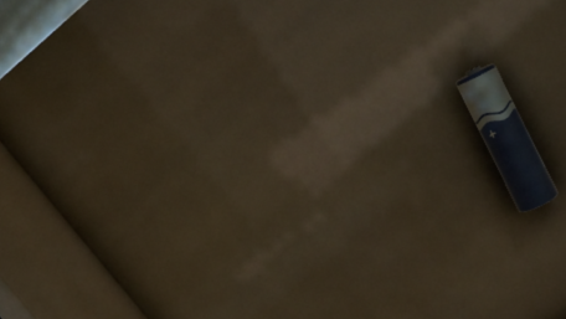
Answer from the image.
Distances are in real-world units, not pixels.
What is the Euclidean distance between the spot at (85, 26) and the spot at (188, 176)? 6.3 centimetres.
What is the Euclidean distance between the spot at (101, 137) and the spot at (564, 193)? 16.0 centimetres.
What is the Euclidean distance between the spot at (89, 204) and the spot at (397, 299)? 11.3 centimetres.
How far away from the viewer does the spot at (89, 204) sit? 39.8 centimetres.
